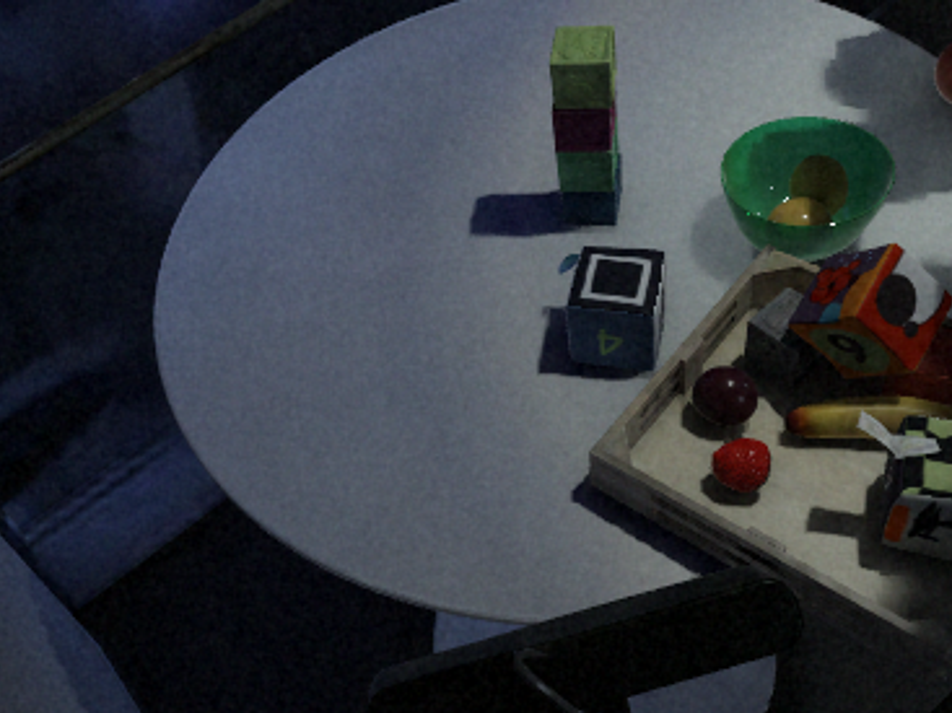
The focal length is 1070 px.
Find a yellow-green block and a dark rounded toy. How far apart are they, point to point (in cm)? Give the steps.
Yellow-green block: at (595, 66), depth ≈ 96.6 cm
Dark rounded toy: at (717, 395), depth ≈ 91.1 cm
Difference across the image ≈ 31.0 cm
Depth difference = 96.6 - 91.1 = 5.5 cm
Total distance = sqrt(difference across the image^2 + depth difference^2) = sqrt(31.0^2 + 5.5^2) = 31.5 cm
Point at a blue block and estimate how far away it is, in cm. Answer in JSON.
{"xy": [603, 208], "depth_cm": 110.9}
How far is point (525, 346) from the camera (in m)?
1.049
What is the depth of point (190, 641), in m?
2.135
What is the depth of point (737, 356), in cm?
98.5
